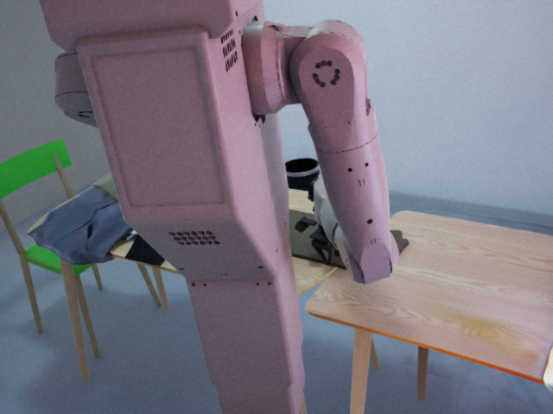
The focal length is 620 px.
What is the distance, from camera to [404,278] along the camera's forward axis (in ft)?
5.408

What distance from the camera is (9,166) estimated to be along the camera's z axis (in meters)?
2.680

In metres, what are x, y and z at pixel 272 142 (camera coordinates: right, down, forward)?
(-0.007, -0.120, 1.153)

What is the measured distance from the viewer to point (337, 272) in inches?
68.01

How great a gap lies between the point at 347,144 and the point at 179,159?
0.303 meters

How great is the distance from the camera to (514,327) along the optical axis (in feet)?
4.614

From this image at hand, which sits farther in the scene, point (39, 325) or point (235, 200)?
point (39, 325)

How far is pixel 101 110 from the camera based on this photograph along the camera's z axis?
2.819ft

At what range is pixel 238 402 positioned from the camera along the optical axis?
4.316 feet

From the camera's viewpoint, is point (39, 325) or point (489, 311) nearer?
point (489, 311)

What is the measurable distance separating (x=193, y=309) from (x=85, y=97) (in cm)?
45.2

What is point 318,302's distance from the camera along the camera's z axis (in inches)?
63.55

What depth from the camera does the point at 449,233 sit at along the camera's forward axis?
1821mm

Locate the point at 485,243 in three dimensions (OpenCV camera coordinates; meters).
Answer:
(0.588, 0.104, 1.739)

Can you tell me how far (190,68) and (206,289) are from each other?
50.9 cm

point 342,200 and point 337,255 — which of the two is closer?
point 342,200

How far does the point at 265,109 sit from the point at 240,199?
0.189m
